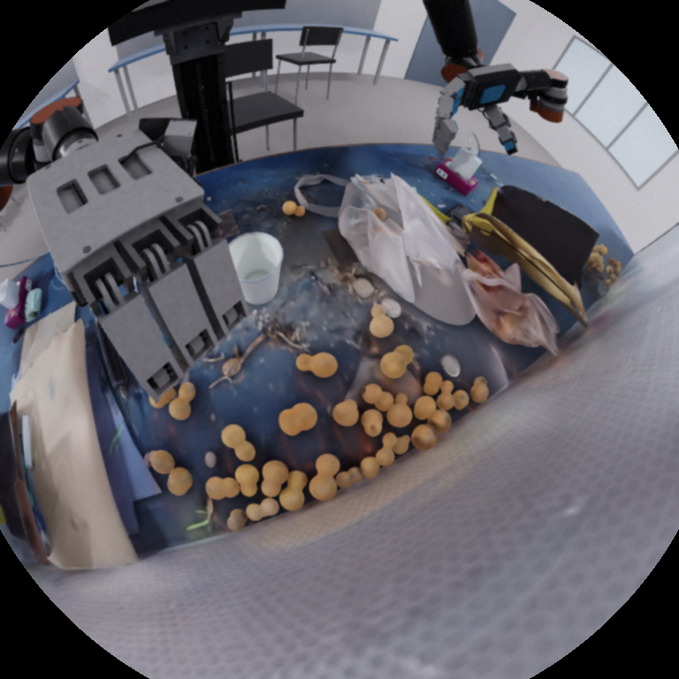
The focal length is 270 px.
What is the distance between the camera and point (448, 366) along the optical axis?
0.364 m

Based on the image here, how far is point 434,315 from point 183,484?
407mm

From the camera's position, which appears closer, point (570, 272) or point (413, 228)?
point (413, 228)

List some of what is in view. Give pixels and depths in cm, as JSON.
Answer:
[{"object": "plastic bag", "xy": [426, 281], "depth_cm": 40.4}, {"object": "dried brown plant", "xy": [229, 370], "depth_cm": 31.0}, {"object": "beige cardboard sheet", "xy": [91, 505], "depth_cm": 18.9}]

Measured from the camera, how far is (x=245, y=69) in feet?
2.727

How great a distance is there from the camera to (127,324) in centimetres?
10.6

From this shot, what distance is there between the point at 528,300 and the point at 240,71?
5.395 ft

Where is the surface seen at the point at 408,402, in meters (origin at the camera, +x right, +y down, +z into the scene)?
(0.092, 0.083, 0.339)

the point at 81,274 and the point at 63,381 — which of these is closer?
the point at 81,274

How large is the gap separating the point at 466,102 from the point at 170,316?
604 mm

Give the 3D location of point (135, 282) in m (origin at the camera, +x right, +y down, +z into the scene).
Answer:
(-0.314, -0.088, 0.324)

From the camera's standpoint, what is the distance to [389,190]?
14.07 inches

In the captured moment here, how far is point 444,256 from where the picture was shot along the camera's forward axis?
294 mm

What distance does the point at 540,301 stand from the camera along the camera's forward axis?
363mm

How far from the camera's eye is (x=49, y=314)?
0.274m

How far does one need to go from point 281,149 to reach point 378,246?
1726 mm

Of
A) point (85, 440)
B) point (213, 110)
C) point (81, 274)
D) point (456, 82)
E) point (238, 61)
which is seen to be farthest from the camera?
point (238, 61)

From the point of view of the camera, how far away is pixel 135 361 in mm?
115
